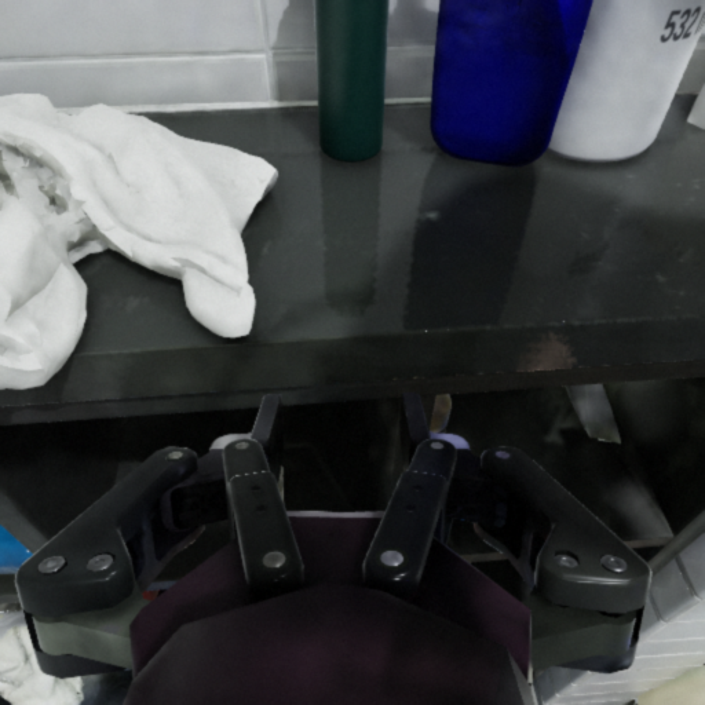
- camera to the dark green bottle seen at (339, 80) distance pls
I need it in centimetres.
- 30.7 centimetres
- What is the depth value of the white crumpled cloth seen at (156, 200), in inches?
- 10.5 inches
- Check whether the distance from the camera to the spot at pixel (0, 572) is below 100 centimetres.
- Yes
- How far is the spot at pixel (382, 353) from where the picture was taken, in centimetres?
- 26.6 centimetres
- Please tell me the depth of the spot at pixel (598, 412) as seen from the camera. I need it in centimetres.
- 55.7 centimetres
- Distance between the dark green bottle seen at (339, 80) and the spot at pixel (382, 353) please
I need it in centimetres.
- 15.3 centimetres
